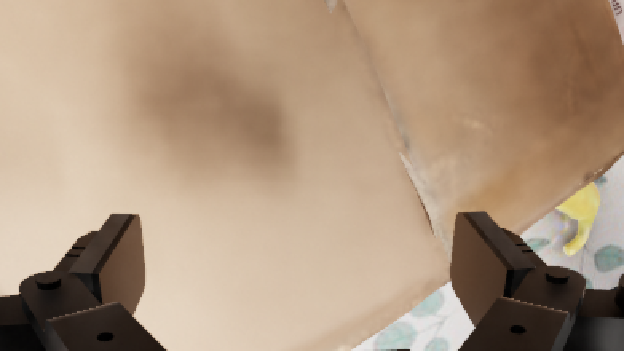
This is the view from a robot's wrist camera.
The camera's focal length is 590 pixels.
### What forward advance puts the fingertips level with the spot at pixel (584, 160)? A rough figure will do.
4 inches

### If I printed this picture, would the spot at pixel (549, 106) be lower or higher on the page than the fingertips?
Higher

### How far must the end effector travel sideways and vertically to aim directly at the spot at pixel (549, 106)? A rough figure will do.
4 inches right, 1 inch up

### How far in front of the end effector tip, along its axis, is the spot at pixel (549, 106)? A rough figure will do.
3 inches

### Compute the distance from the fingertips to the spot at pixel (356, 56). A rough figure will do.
3 inches

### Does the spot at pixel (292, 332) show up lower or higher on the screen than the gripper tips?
Lower

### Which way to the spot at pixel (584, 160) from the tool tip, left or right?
Right

